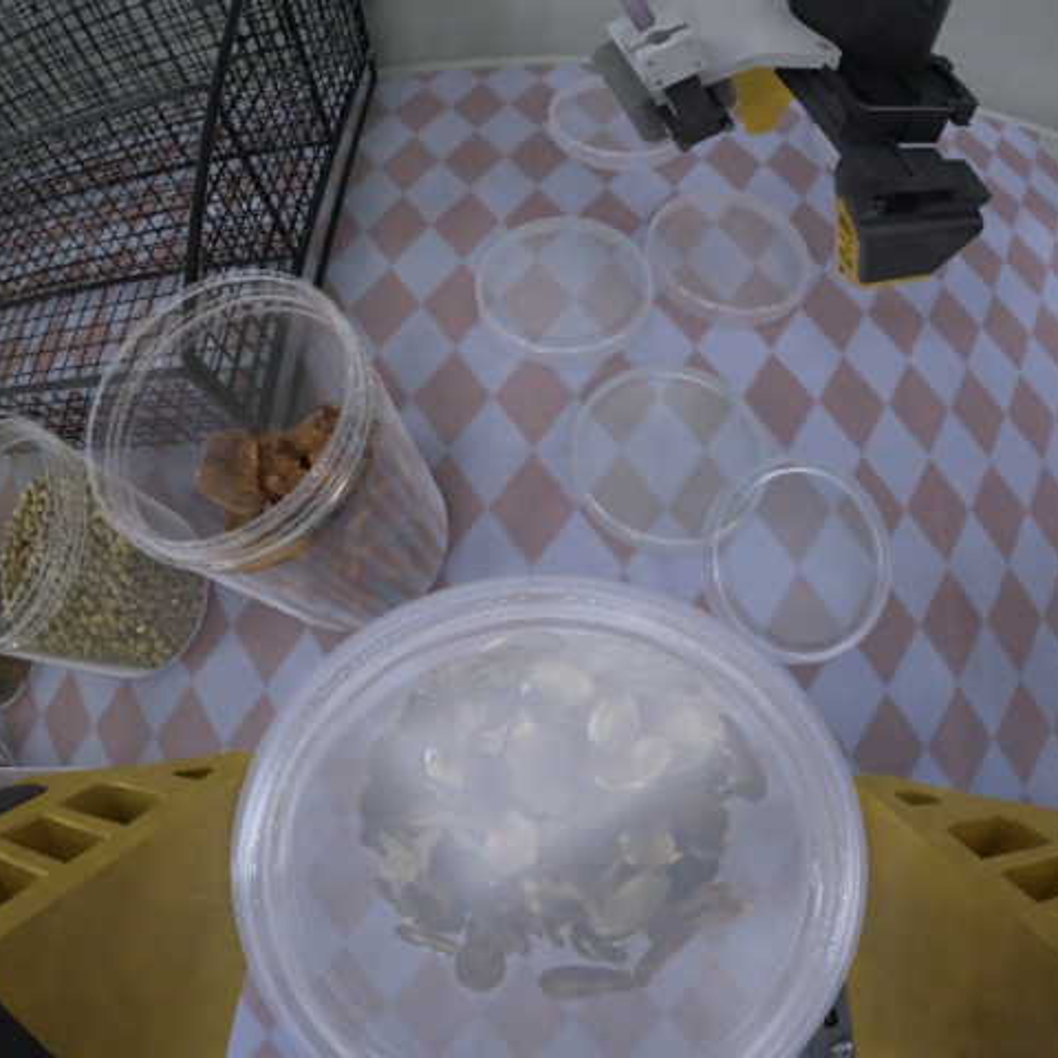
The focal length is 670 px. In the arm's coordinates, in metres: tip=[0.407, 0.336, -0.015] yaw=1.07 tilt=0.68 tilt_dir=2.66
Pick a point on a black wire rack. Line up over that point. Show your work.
Black wire rack: at (76, 382)
Where the gripper would land: (554, 784)
Error right in the image: about -0.187 m
Error up in the image: about 0.120 m
Image right, in the arm's axes = (cos(yaw), sin(yaw)) = (cos(1.07), sin(1.07)) = (0.480, 0.877)
Image up, in the arm's axes = (-sin(yaw), cos(yaw)) = (-0.877, 0.480)
Move = error right * image right + error up * image up = -0.187 * (0.480, 0.877) + 0.120 * (-0.877, 0.480) = (-0.195, -0.106) m
New position = tip + move = (0.407, 0.336) + (-0.195, -0.106) = (0.212, 0.230) m
Distance to move = sqrt((-0.195)^2 + (-0.106)^2) = 0.222 m
Lined up before the move (within 0.02 m)? 0.222 >= 0.02, so no
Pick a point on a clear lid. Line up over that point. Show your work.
Clear lid: at (715, 263)
Where the gripper would land: (554, 784)
Error right in the image: about 0.070 m
Error up in the image: about 0.225 m
Image right, in the arm's axes = (cos(yaw), sin(yaw)) = (cos(1.07), sin(1.07)) = (0.480, 0.877)
Image up, in the arm's axes = (-sin(yaw), cos(yaw)) = (-0.877, 0.480)
Move = error right * image right + error up * image up = 0.070 * (0.480, 0.877) + 0.225 * (-0.877, 0.480) = (-0.164, 0.169) m
New position = tip + move = (0.407, 0.336) + (-0.164, 0.169) = (0.243, 0.505) m
Distance to move = sqrt((-0.164)^2 + 0.169^2) = 0.235 m
Lined up before the move (within 0.02 m)? 0.235 >= 0.02, so no
